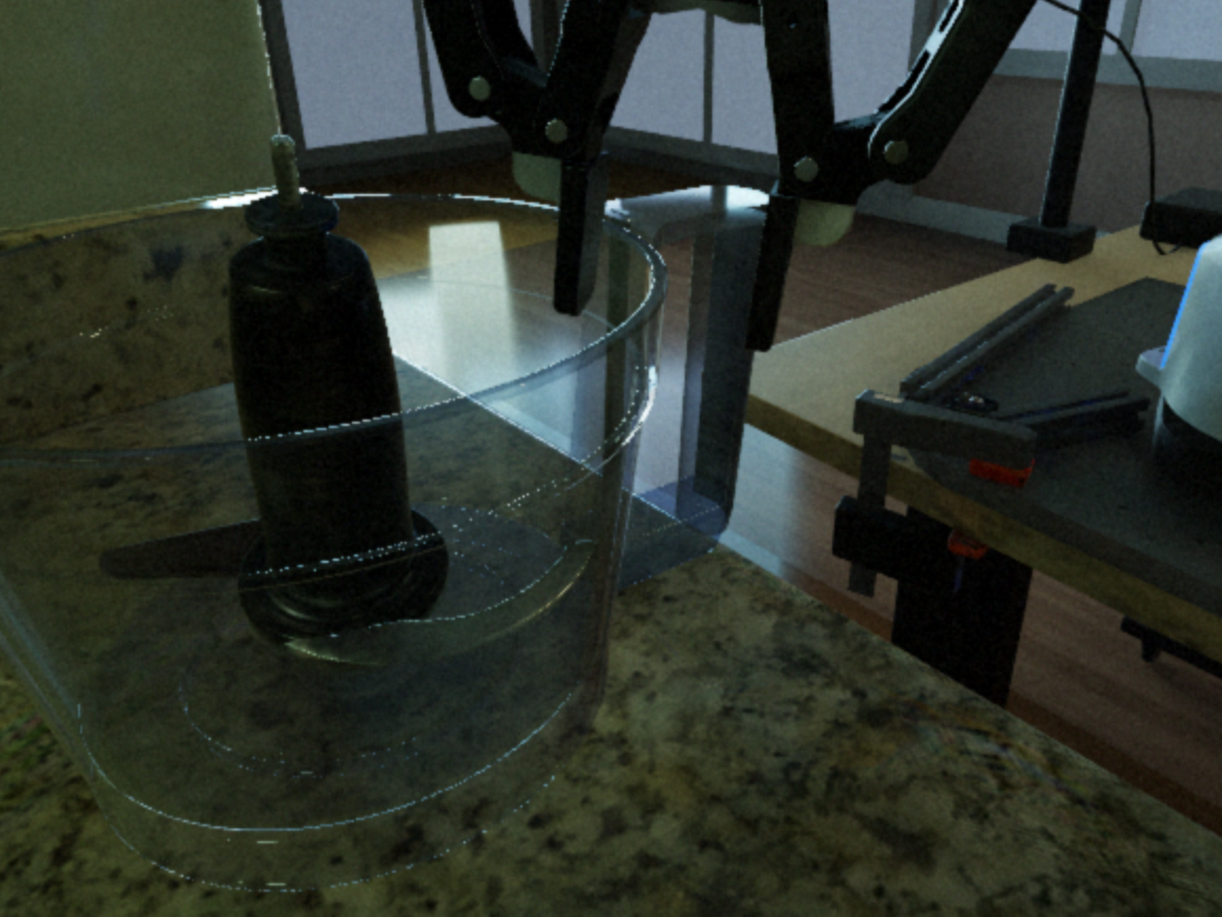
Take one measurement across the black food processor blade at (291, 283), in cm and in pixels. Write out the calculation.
Real span ≈ 3.5 cm
Endpoints: (228, 294), (372, 270)
Apparent span = √((372 − 228)² + (294 − 270)²) = 146 px
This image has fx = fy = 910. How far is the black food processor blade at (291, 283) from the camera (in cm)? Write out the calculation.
Distance from the camera = focal length × real span ÷ apparent span = 910 × 3.5 ÷ 146 = 21.8 cm
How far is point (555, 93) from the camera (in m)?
0.199
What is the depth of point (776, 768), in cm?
27.5
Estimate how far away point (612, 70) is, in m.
0.200
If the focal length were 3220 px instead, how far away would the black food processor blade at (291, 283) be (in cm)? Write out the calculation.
Distance from the camera = focal length × real span ÷ apparent span = 3220 × 3.5 ÷ 146 = 77.2 cm
